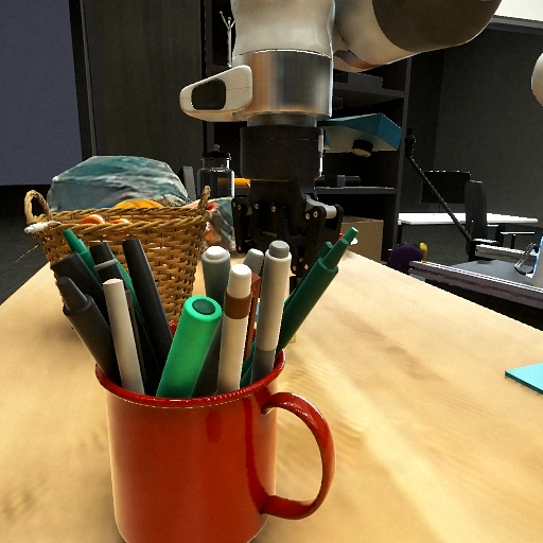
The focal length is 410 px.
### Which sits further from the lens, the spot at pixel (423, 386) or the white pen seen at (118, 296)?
spot at pixel (423, 386)

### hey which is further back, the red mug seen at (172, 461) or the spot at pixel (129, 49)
spot at pixel (129, 49)

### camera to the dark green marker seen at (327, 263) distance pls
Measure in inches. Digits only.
6.2

